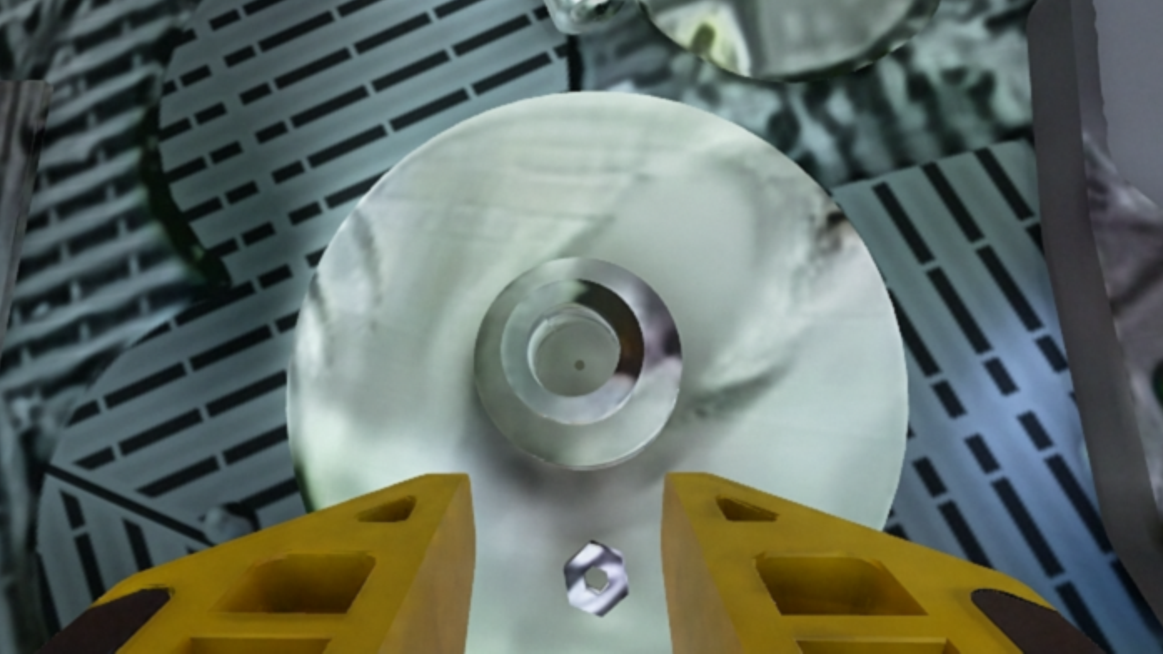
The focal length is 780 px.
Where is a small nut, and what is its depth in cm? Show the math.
Location: (576, 576)
Opposite edges: (570, 604), (622, 553)
Span in the image = sqrt((622 - 570)^2 + (604 - 553)^2) = 73 px
Physical span ≈ 1.4 cm
Distance = focal length * physical span / span in the image = 780 * 1.4 / 73 = 15.0 cm
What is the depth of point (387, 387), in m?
0.171
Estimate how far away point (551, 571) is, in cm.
15.9
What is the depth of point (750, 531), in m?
0.073
